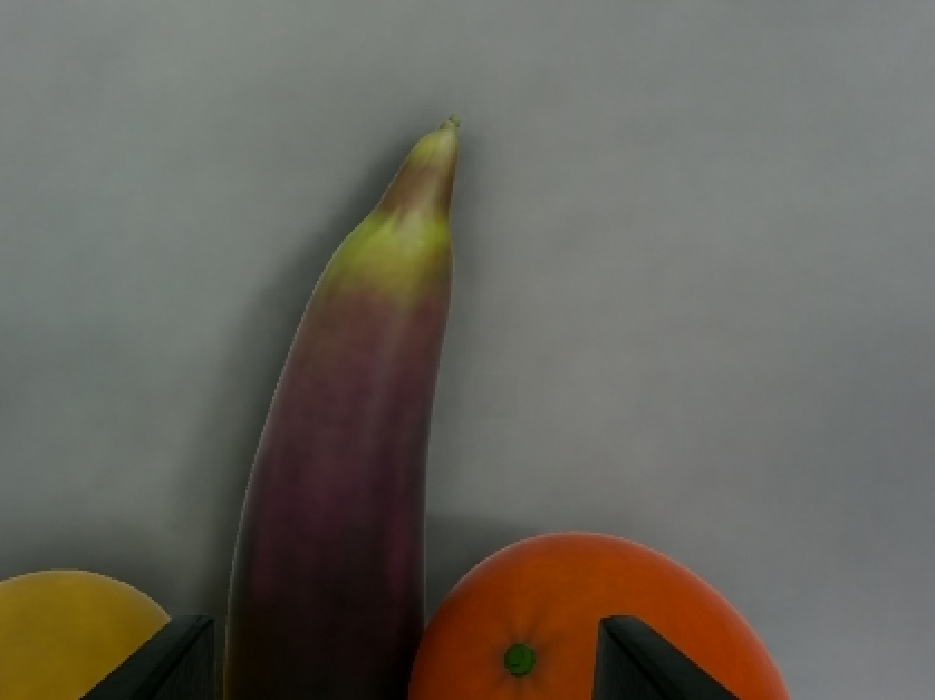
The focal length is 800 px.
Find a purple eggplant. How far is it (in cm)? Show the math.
Location: (349, 424)
Opposite edges: (272, 401), (432, 414)
Size in the image = sqrt((432 - 272)^2 + (414 - 401)^2) = 161 px
Actual size ≈ 3.4 cm
Depth = focal length * actual size / size in the image = 800 * 3.4 / 161 = 16.9 cm
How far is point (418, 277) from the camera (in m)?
0.16
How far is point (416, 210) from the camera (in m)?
0.17
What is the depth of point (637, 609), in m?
0.14
